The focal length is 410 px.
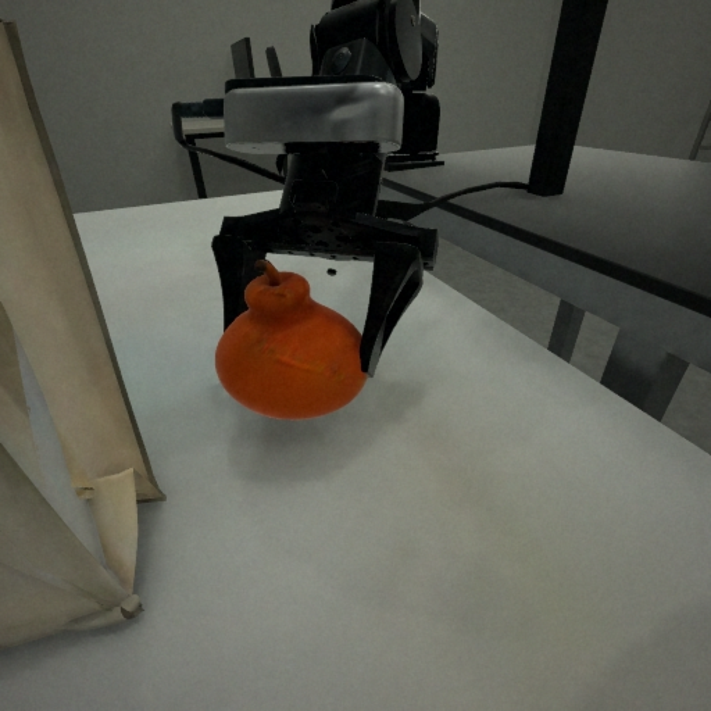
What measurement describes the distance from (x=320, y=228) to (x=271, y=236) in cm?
3.8

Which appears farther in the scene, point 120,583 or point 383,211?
point 383,211

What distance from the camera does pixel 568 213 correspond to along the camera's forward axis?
42.3 centimetres

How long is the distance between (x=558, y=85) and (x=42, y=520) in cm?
54.7

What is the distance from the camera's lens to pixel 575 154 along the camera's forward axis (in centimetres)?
73.6

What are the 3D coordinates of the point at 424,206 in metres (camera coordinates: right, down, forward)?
(0.070, -0.151, 0.419)

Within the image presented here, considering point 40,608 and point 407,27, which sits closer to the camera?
point 40,608

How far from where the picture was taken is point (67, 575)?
162 mm

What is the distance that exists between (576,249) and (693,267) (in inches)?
3.04

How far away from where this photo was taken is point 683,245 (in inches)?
13.19

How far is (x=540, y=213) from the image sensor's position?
426 millimetres

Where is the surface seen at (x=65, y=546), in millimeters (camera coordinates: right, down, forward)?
(-110, 73, 157)

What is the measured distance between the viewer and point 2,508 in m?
0.139

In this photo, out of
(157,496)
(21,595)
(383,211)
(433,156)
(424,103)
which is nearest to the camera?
(21,595)

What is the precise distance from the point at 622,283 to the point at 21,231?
1.217 ft

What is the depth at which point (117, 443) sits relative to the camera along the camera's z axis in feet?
0.689

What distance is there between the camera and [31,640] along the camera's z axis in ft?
0.578
